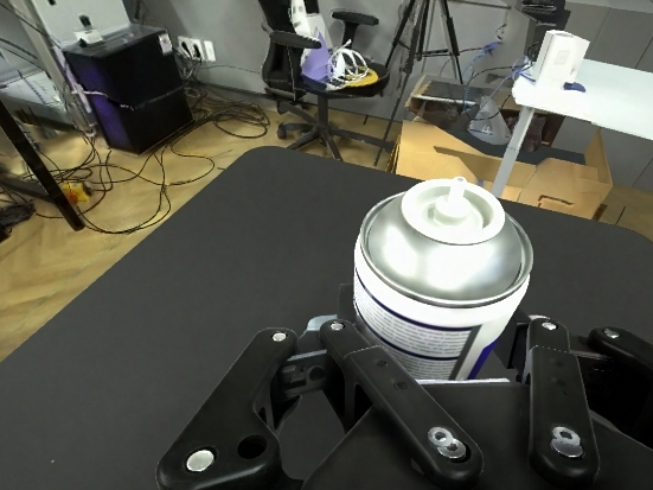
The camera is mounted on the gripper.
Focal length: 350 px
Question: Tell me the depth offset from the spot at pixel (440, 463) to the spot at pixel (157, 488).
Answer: About 8.5 in.

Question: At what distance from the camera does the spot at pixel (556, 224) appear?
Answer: About 20.2 in.

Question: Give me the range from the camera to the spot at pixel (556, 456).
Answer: About 2.3 in.

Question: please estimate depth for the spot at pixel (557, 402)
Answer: About 2.9 in.

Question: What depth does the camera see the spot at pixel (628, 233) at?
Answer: About 19.6 in.

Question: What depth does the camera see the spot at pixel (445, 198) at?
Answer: About 4.2 in.

